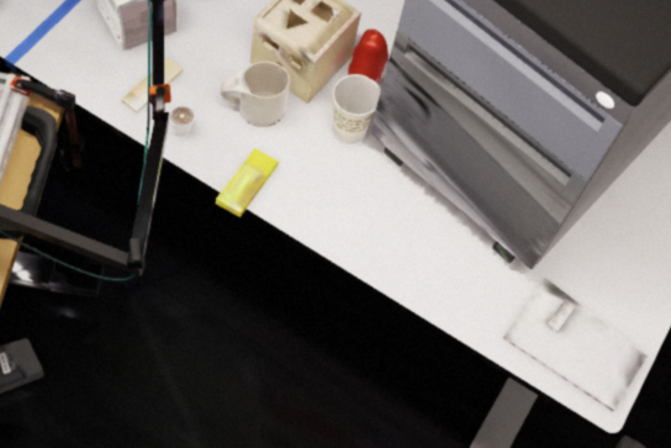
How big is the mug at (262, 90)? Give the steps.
True size ~ 11.9 cm
Opposite edges: (240, 112), (285, 69)
Size in the image = sqrt((285 - 240)**2 + (112 - 69)**2) = 62 px
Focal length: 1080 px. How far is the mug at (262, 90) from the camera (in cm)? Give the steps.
Distance = focal length * true size / size in the image = 1080 * 11.9 / 62 = 207.3 cm
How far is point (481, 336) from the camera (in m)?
1.833
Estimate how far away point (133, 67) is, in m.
2.025
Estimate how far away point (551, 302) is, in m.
1.871
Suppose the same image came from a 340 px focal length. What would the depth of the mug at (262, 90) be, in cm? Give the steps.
Distance = focal length * true size / size in the image = 340 * 11.9 / 62 = 65.3 cm
